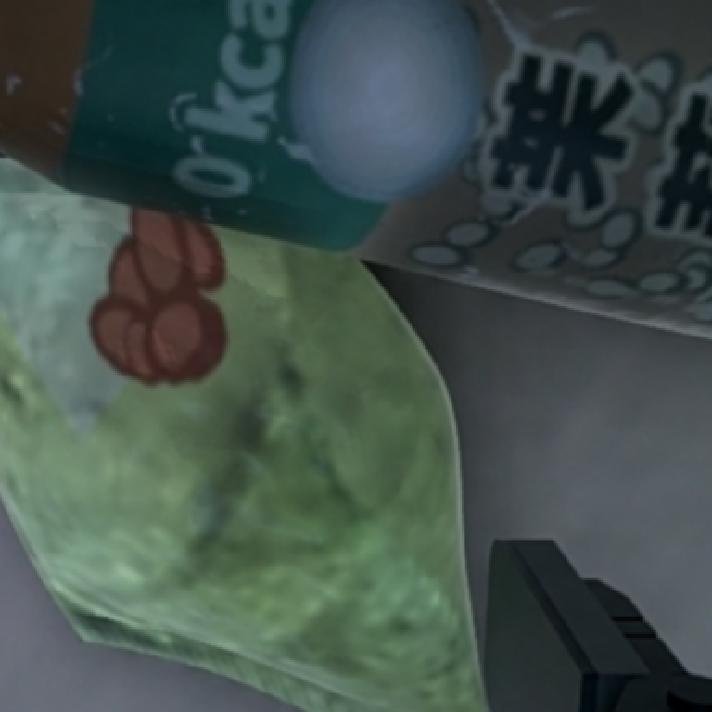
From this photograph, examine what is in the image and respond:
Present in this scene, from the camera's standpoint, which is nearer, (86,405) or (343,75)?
(343,75)

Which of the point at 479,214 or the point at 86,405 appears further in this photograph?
the point at 86,405

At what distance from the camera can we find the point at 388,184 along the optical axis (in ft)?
0.451

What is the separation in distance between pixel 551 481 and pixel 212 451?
0.075 meters

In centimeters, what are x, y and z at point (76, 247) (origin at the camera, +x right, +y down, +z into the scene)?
(-3.9, -1.5, 16.6)

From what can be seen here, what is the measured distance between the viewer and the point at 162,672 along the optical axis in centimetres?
21.4

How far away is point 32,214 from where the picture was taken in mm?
169

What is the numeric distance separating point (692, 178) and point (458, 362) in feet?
0.246

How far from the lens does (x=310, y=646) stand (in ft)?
0.589

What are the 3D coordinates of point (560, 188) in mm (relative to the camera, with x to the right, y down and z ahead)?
(23, -19, 138)

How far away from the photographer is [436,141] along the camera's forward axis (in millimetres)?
135

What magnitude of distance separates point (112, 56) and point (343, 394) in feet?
0.195

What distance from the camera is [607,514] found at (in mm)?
217

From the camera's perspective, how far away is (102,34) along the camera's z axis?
128 mm

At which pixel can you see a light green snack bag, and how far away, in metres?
(149, 392), 0.161 metres

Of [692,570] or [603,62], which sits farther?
[692,570]

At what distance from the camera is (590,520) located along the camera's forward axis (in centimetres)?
21.7

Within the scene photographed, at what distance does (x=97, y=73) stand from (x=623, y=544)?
13.3 centimetres
